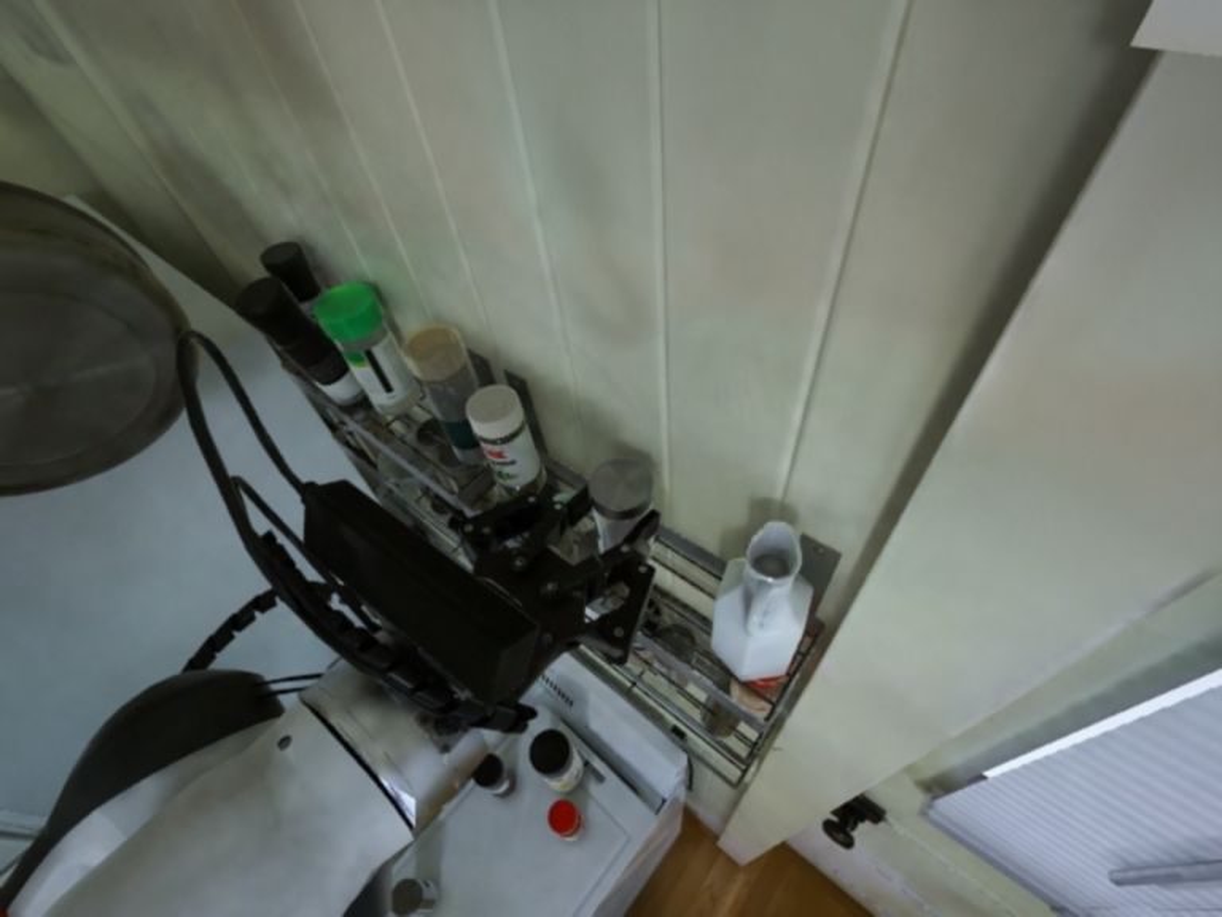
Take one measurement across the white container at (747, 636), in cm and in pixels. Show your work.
True size ≈ 5.3 cm
Edges: (719, 587), (806, 616)
Apparent size = √((806 - 719)² + (616 - 587)²) = 92 px
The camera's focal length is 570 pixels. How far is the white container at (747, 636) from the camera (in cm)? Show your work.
Distance = focal length · true size / apparent size = 570 · 5.3 / 92 = 32.8 cm
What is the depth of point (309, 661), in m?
1.10
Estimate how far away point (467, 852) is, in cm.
94.1
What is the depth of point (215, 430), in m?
0.76
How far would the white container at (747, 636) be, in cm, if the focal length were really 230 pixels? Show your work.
Distance = focal length · true size / apparent size = 230 · 5.3 / 92 = 13.2 cm
